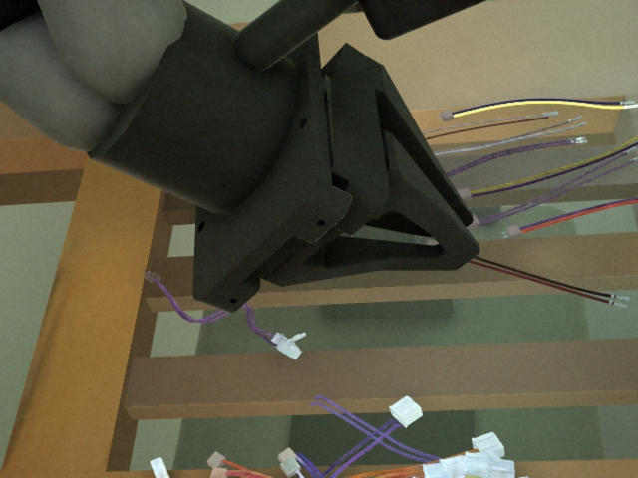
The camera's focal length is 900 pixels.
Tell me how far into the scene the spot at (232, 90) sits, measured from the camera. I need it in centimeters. approximately 26.4cm
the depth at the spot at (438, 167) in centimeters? approximately 32.9cm
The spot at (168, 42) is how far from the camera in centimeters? approximately 25.4cm
